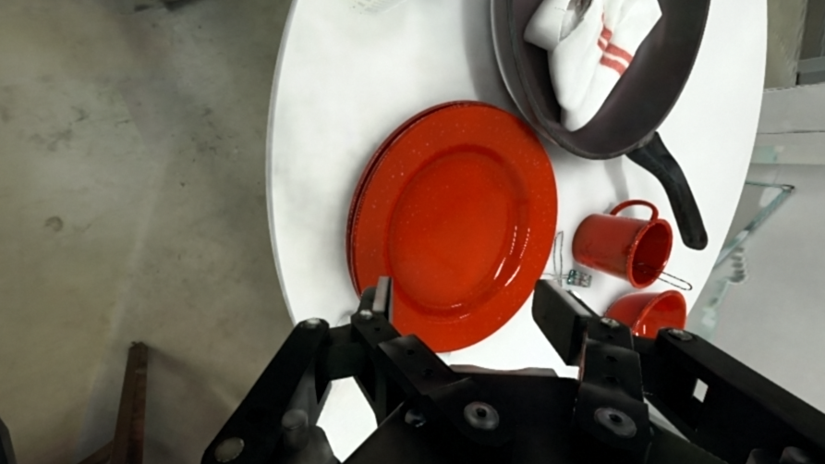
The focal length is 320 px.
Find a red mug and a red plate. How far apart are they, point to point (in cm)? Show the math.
Red mug: at (629, 241), depth: about 39.3 cm
Red plate: at (488, 217), depth: about 36.3 cm
Offset in the image plane: about 18.3 cm
Depth offset = 39.3 - 36.3 = 3.0 cm
Total distance = sqrt(offset in the image plane^2 + depth offset^2) = sqrt(18.3^2 + 3.0^2) = 18.5 cm
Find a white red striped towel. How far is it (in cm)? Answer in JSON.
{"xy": [594, 54], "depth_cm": 35.4}
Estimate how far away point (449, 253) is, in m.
0.349
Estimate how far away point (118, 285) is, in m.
0.854
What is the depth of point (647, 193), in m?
0.514
